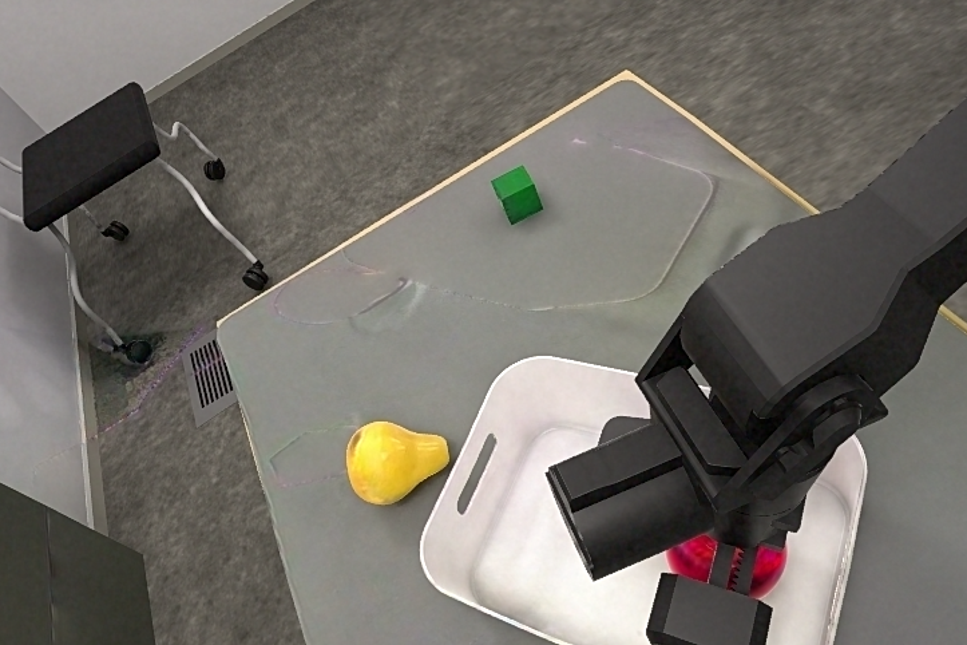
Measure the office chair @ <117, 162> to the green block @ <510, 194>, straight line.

158.0 centimeters

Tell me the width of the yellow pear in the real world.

7.8 centimeters

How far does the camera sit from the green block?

80.6 centimeters

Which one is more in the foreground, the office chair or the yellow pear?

the yellow pear

